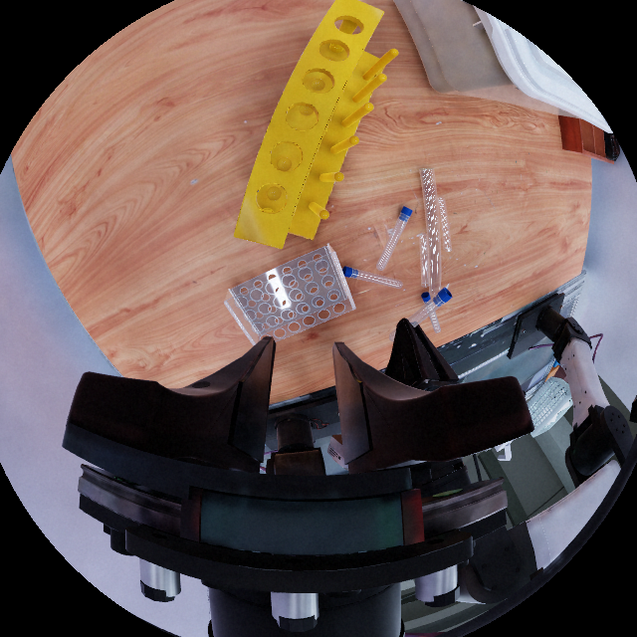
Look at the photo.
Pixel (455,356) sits 41.9 cm from the camera.
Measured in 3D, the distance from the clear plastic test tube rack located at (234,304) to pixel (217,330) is 7.8 cm.
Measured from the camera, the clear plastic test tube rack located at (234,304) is 25.2 cm away.
